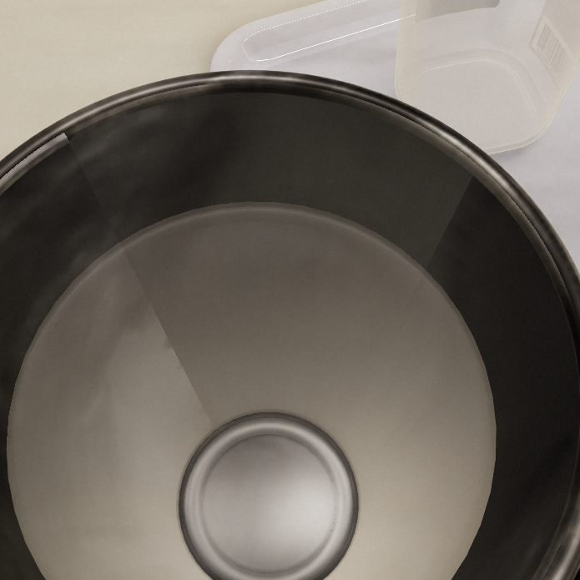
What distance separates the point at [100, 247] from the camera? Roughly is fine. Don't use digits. Eleven centimetres
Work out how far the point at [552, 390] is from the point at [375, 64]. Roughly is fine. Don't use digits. Twenty-four centimetres
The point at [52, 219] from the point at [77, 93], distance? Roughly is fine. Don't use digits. Twenty-one centimetres
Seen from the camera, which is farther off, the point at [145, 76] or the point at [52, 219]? The point at [145, 76]
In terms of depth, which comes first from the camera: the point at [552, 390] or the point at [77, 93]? The point at [552, 390]
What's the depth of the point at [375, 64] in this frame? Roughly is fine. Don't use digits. Twenty-nine centimetres
